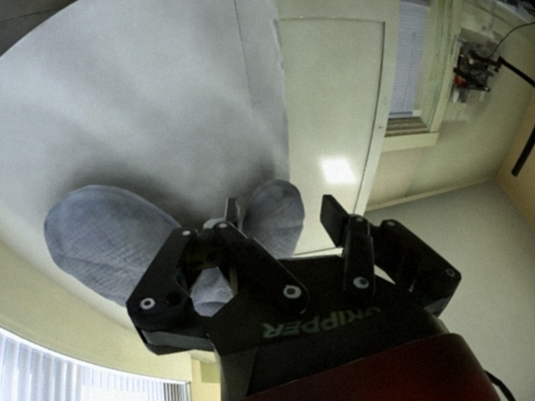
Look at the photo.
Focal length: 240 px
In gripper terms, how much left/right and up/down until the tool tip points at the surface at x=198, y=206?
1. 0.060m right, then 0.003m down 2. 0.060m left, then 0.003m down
2
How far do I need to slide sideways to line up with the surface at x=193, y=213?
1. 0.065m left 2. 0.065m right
1
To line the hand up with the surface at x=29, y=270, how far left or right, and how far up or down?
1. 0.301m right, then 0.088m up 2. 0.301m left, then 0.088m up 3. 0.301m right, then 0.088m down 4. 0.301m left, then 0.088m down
4
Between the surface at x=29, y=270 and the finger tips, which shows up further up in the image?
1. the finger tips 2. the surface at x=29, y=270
1
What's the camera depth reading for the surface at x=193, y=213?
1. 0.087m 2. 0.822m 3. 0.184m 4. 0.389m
3
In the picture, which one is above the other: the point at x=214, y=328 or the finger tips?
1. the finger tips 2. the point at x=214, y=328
1
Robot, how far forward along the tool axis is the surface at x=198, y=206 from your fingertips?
0.008m
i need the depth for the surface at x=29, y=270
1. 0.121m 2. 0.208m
2
